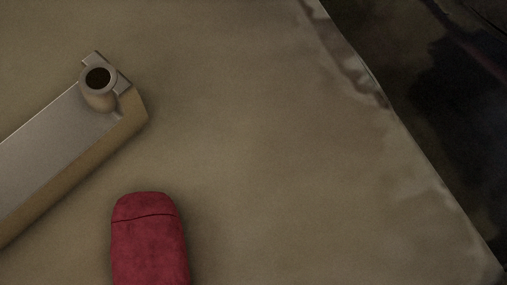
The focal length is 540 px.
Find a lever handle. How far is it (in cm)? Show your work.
Pixel: (61, 146)
Endpoints: (27, 121), (79, 181)
Apparent span = sqrt((79 - 27)^2 + (181 - 121)^2) = 79 px
Actual span ≈ 3.1 cm
Depth = focal length * actual span / apparent span = 540 * 3.1 / 79 = 21.2 cm
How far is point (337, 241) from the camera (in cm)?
21.7
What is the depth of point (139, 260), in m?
0.20
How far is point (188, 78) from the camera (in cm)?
24.6
